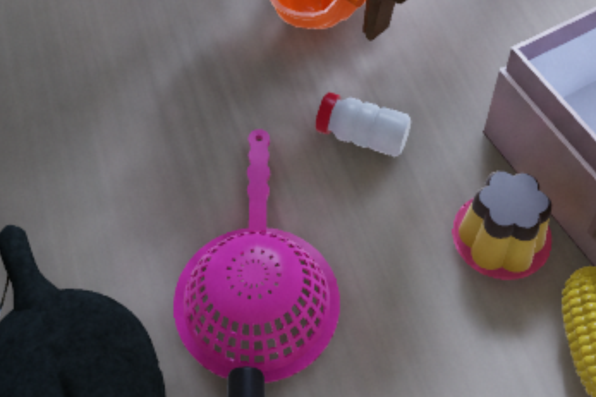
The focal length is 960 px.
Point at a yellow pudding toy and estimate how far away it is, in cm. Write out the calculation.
Pixel: (500, 224)
Endpoints: (501, 171), (501, 277)
Apparent span = 277 - 171 = 106 px
True span ≈ 5.0 cm
Depth = focal length * true span / apparent span = 960 * 5.0 / 106 = 45.3 cm
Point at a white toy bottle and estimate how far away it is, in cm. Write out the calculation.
Pixel: (387, 131)
Endpoints: (318, 110), (406, 137)
Apparent span = sqrt((406 - 318)^2 + (137 - 110)^2) = 92 px
True span ≈ 4.5 cm
Depth = focal length * true span / apparent span = 960 * 4.5 / 92 = 47.0 cm
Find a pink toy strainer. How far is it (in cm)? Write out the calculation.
Pixel: (267, 241)
Endpoints: (213, 239), (339, 301)
Apparent span = sqrt((339 - 213)^2 + (301 - 239)^2) = 140 px
True span ≈ 6.7 cm
Depth = focal length * true span / apparent span = 960 * 6.7 / 140 = 45.9 cm
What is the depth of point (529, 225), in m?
0.417
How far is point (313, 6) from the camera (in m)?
0.538
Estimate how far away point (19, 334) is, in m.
0.375
